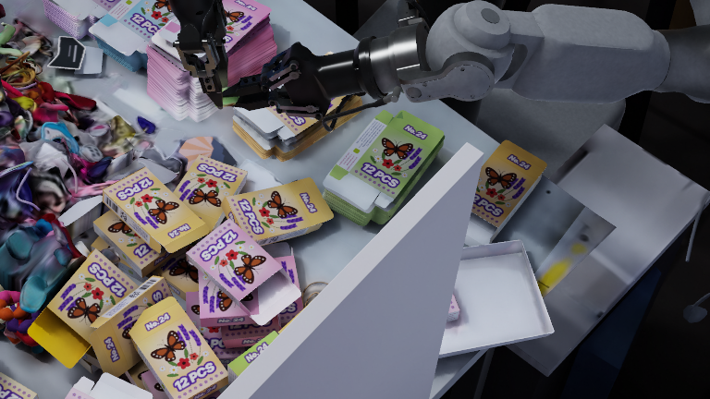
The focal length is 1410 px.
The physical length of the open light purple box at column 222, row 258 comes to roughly 0.12 meters.
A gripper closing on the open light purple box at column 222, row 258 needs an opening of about 0.07 meters.
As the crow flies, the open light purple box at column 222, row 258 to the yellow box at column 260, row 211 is 0.12 meters.
